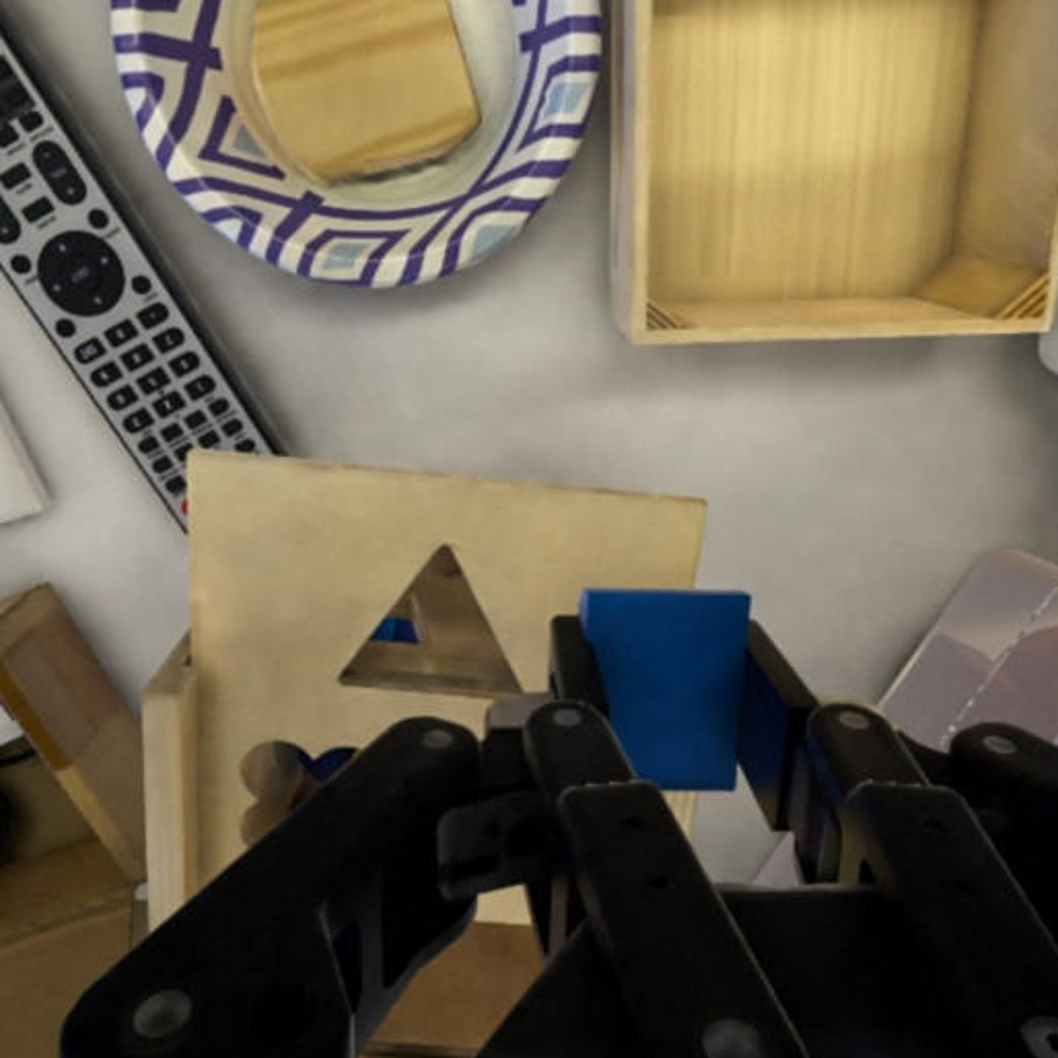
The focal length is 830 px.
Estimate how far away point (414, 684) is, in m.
0.218
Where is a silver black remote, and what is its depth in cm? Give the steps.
Location: (73, 287)
Edges: (9, 281), (131, 200)
Span in pixels = √((131 - 9)² + (281 - 200)²) = 146 px
True span ≈ 5.0 cm
Depth = focal length × true span / span in pixels = 830 × 5.0 / 146 = 28.4 cm
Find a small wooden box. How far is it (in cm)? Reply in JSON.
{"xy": [785, 95], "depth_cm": 29.3}
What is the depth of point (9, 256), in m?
0.288
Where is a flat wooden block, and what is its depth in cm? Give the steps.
Location: (365, 42)
Edges: (257, 98), (460, 40)
Span in pixels = √((460 - 257)² + (98 - 40)²) = 211 px
True span ≈ 7.3 cm
Depth = focal length × true span / span in pixels = 830 × 7.3 / 211 = 28.7 cm
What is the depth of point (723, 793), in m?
0.381
